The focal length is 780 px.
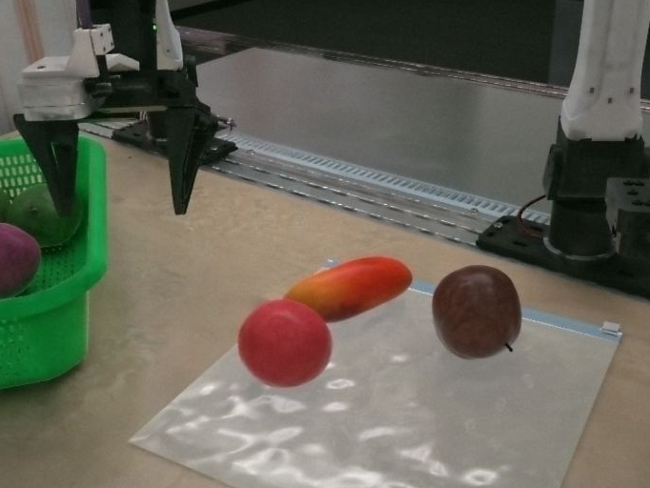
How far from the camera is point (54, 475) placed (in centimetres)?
55.3

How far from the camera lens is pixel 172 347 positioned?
2.247 ft

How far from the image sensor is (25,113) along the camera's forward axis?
49.1 centimetres

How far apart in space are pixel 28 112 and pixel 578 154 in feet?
1.49

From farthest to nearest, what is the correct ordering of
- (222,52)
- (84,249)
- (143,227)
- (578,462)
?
(222,52)
(143,227)
(84,249)
(578,462)

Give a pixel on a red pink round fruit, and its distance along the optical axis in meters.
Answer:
(300,350), 0.581 meters

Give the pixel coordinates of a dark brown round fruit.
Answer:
[467,294]

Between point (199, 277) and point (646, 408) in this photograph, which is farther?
point (199, 277)

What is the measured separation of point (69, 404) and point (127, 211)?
1.182ft

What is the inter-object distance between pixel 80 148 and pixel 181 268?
0.631 ft

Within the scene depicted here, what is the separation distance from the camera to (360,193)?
958 mm

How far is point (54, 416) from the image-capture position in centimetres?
61.0

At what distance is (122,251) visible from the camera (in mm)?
848

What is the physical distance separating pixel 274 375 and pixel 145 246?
32.9 cm

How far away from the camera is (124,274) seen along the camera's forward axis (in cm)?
80.2

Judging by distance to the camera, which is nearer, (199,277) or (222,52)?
(199,277)

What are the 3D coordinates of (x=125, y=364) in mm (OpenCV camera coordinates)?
(-171, 103, 666)

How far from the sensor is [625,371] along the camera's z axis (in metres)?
0.63

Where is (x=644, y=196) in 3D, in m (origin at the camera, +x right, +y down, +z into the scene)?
(0.175, -0.026, 0.423)
